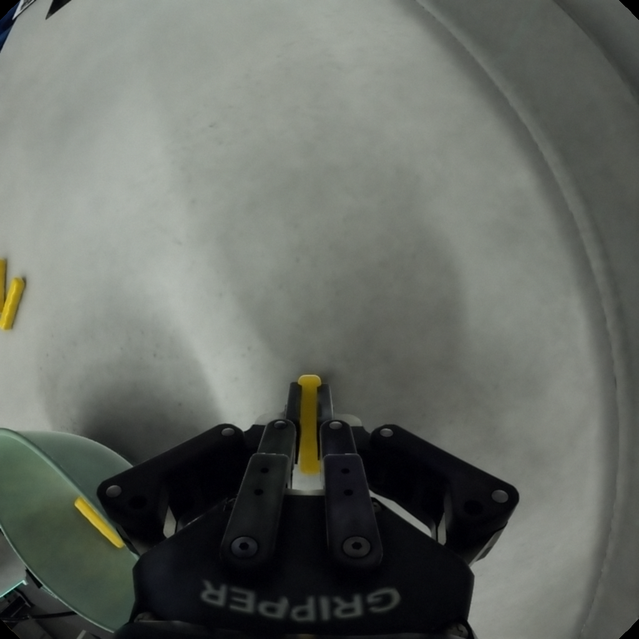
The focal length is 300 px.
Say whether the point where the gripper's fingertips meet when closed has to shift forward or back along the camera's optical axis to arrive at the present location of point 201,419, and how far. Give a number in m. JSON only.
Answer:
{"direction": "forward", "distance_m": 0.021}

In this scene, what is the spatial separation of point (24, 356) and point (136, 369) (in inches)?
5.60

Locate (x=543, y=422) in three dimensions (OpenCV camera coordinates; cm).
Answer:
(16.8, 7.7, 17.4)

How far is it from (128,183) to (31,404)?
21.6cm

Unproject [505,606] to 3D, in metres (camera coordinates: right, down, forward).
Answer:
(0.205, 0.316, 0.177)

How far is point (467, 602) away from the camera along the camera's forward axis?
0.039 metres

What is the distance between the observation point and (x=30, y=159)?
175 millimetres

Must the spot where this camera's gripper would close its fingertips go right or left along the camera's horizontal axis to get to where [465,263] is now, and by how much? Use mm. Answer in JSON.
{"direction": "right", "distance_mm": 97}

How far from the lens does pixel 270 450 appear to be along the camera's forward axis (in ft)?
0.306

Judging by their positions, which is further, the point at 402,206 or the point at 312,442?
the point at 402,206

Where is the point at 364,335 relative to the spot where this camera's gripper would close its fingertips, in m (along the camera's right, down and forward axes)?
(0.031, -0.034, 0.019)

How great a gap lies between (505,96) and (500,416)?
0.254 metres

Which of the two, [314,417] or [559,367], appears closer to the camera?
[314,417]

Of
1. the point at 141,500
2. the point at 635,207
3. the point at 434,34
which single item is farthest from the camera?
the point at 434,34

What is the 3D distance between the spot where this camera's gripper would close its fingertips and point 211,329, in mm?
74

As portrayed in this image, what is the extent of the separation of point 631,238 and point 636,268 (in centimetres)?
2.2

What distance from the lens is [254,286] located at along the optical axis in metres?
0.175

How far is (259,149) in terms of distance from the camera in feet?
0.568

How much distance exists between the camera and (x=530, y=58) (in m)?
0.127

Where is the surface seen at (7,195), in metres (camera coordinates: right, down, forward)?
(-0.331, -0.132, 0.176)

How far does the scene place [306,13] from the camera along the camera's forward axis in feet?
0.560

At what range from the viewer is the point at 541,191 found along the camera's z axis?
6.74 inches

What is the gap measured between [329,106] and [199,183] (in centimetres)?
10.3

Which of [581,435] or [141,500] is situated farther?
[581,435]

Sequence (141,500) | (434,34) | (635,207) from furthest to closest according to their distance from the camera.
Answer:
(434,34) → (635,207) → (141,500)

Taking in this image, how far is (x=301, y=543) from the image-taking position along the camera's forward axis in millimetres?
59

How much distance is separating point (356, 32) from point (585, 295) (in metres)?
0.285
